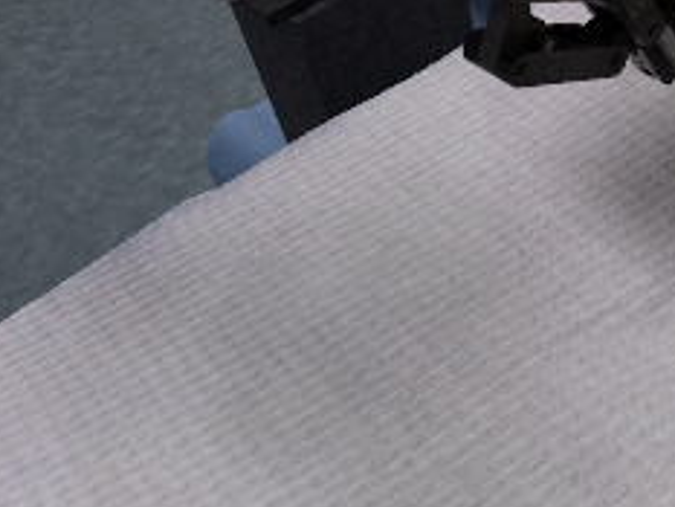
Report the depth value at the point at (653, 111). (in centimeters)
Answer:
48.2
How far is the point at (42, 409) from me, looking through this camera (centimeters)?
Answer:
45.5
The point at (323, 4) closer than the point at (224, 447)?
Answer:
Nope
